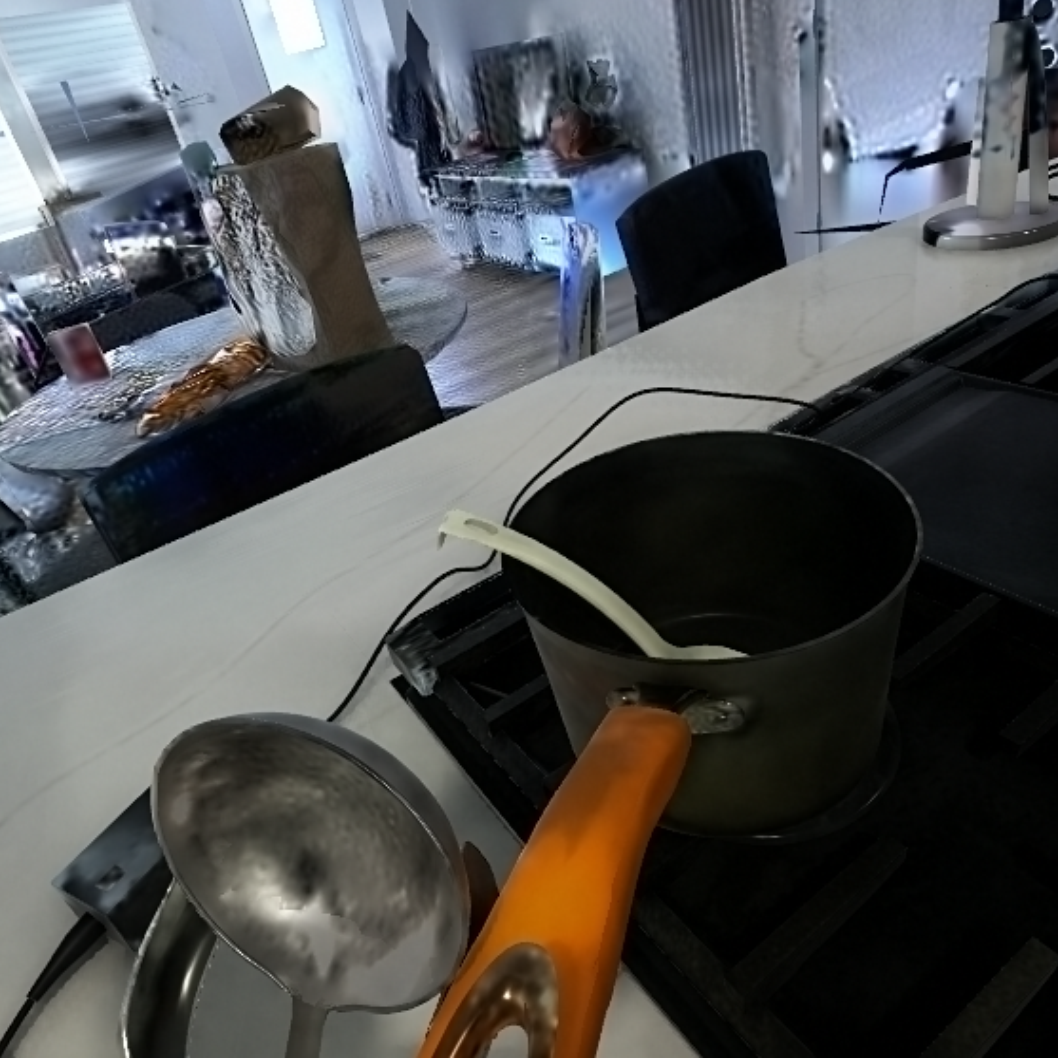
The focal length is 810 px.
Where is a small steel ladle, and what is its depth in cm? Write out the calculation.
Position in the image: (378, 848)
Opposite edges: (229, 716), (410, 1008)
Apparent size = sqrt((410 - 229)^2 + (1008 - 716)^2) = 344 px
Physical size: about 6.8 cm
Distance from the camera = focal length * physical size / apparent size = 810 * 6.8 / 344 = 16.0 cm
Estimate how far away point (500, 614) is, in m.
0.51
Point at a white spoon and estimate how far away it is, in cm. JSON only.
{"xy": [593, 587], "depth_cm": 35.3}
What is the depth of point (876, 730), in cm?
33.7
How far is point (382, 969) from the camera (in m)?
0.17
